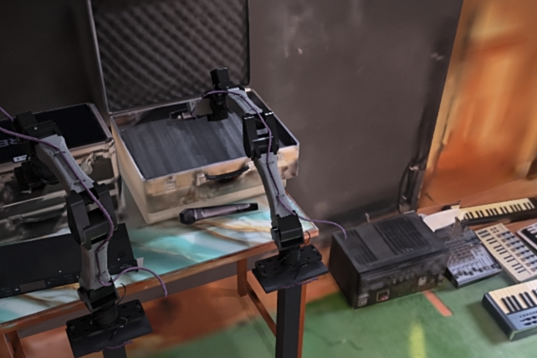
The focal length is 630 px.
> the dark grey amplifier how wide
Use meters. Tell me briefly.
Something like 0.37 metres.
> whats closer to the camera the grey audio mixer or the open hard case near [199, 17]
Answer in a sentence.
The open hard case is nearer the lens.
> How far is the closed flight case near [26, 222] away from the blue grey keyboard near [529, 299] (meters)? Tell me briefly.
Just about 2.14 metres.
